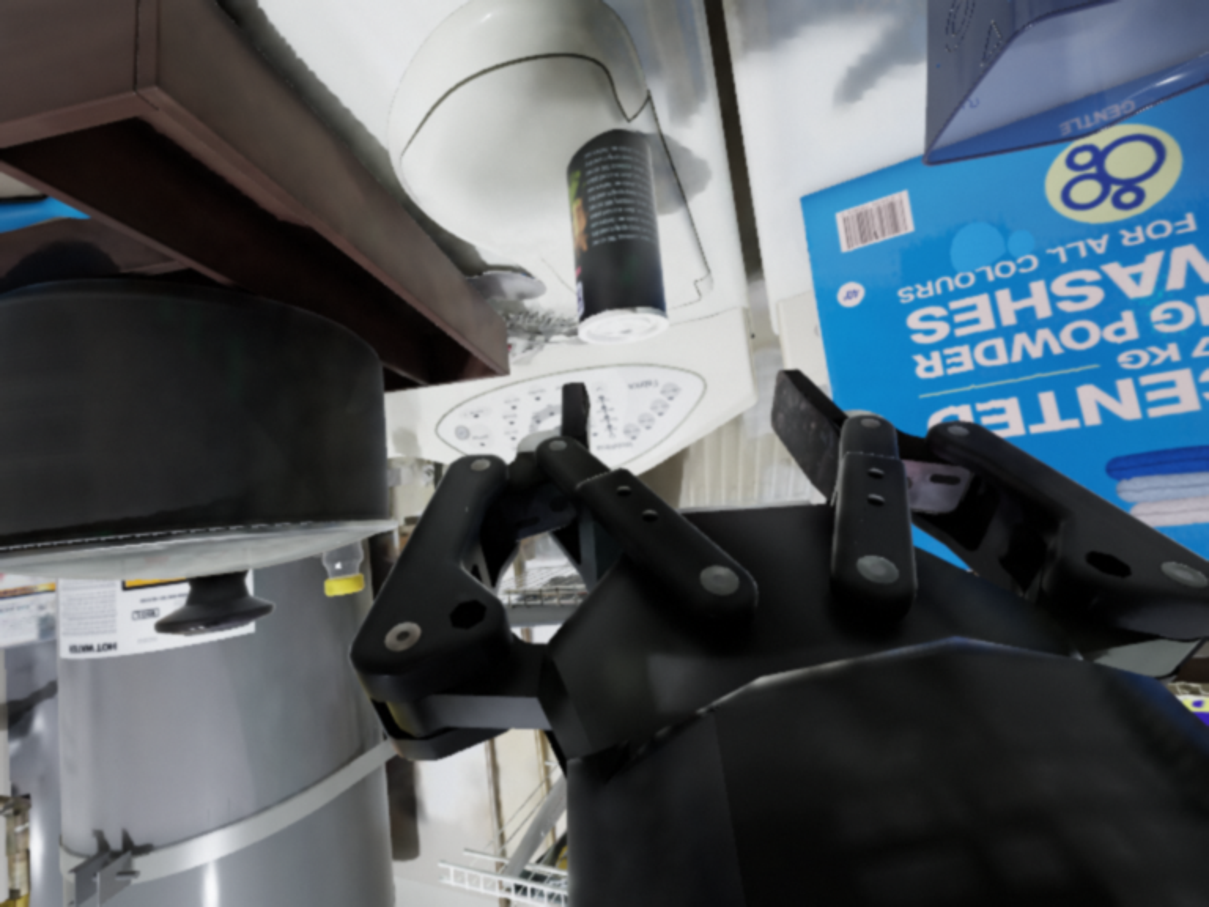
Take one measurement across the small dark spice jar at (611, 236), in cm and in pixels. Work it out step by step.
Physical size ≈ 4.0 cm
Edge pixels: (573, 239), (659, 233)
Size in the image = √((659 - 573)² + (239 - 233)²) = 86 px
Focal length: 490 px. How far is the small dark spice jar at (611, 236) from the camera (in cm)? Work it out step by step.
Depth = focal length · physical size / size in the image = 490 · 4.0 / 86 = 22.8 cm
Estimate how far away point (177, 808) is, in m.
0.722
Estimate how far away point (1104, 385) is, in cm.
25.2
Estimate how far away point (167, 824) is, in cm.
71.7
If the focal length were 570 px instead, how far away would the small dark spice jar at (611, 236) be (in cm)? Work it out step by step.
Depth = focal length · physical size / size in the image = 570 · 4.0 / 86 = 26.5 cm
